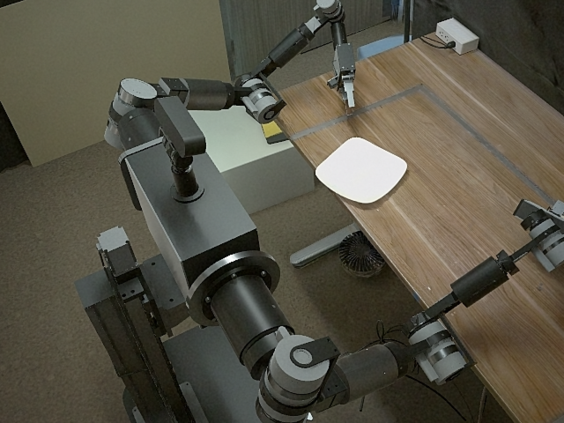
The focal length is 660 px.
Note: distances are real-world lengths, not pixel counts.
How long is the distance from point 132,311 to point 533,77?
138.0 cm

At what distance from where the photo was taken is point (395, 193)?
1811 millimetres

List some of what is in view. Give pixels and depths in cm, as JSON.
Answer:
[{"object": "white power outlet box", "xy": [451, 31], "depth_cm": 219.8}, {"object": "white plate", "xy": [382, 169], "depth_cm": 186.1}]

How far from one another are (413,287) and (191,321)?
1228 mm

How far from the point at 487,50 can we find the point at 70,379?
1889 mm

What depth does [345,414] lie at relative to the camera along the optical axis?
2.318 meters

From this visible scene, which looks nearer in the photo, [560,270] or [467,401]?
[560,270]

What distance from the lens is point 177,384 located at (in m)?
1.756

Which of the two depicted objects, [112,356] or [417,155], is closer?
[112,356]

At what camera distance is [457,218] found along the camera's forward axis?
1.742 m

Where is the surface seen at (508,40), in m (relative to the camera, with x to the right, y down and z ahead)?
(0.696, -0.528, 2.044)

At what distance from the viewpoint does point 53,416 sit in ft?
7.818

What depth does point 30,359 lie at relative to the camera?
2541mm

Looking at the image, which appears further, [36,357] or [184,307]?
[36,357]

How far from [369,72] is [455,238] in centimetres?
71.2

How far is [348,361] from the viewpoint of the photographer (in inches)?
51.65

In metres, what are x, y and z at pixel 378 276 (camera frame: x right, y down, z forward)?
(0.391, 0.262, 2.688)

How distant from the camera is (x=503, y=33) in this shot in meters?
2.050
